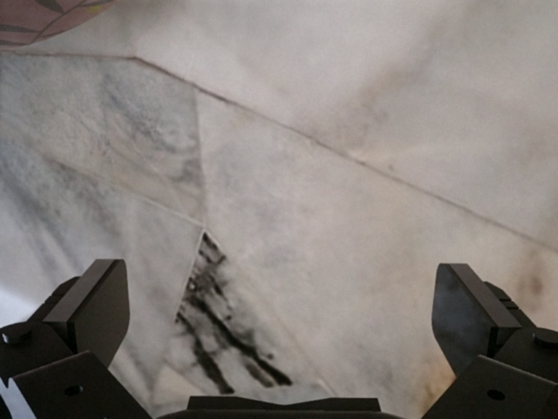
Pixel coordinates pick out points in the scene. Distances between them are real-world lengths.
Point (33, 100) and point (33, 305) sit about 28 cm from each other.
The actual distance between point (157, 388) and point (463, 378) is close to 68 cm.
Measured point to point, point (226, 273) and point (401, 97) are 28 cm apart.
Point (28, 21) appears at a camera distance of 42 cm.
